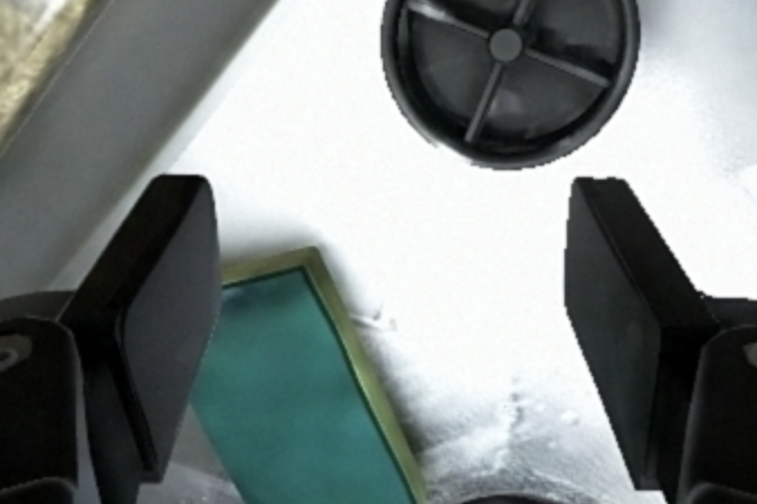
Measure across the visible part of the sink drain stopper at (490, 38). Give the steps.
Physical size ≈ 8.6 cm
Endpoints: (381, 38), (640, 38)
Apparent size = 640 - 381 = 259 px
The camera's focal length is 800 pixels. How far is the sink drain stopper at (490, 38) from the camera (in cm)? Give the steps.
Distance = focal length * physical size / apparent size = 800 * 8.6 / 259 = 26.6 cm
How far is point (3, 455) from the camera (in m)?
0.06
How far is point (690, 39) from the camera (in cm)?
28.5
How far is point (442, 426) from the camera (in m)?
0.36
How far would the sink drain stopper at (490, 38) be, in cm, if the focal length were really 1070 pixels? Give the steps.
Distance = focal length * physical size / apparent size = 1070 * 8.6 / 259 = 35.5 cm
